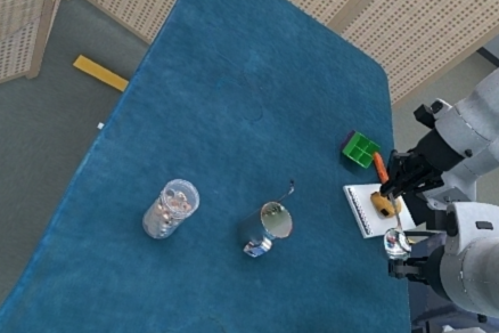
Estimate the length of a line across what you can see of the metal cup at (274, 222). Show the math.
Real size ≈ 6.5 cm
Edges: (262, 207), (285, 235)
Size in pixels = √((285 - 262)² + (235 - 207)²) = 36 px
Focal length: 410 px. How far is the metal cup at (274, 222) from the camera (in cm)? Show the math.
Distance from the camera = focal length · real size / size in pixels = 410 · 6.5 / 36 = 74.0 cm
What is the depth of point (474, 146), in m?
0.675
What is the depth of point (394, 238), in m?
0.757
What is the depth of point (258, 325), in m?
0.652
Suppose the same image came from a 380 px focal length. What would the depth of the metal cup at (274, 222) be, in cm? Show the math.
Distance from the camera = focal length · real size / size in pixels = 380 · 6.5 / 36 = 68.6 cm
